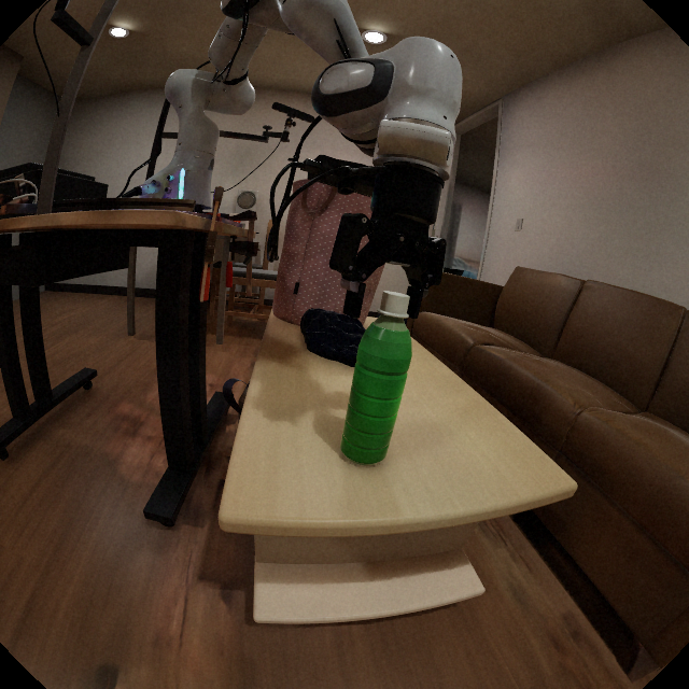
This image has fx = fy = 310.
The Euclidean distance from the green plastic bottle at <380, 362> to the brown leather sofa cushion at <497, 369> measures 0.853 metres.
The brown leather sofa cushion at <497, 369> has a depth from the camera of 1.015 metres.
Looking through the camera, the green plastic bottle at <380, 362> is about 0.330 metres away.
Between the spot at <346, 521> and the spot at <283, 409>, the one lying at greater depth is the spot at <283, 409>.
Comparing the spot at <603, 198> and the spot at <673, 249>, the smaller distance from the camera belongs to the spot at <673, 249>.
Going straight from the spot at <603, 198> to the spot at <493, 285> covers 0.898 metres.
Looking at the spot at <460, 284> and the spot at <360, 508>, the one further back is the spot at <460, 284>.
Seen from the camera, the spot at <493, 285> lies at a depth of 1.798 metres.
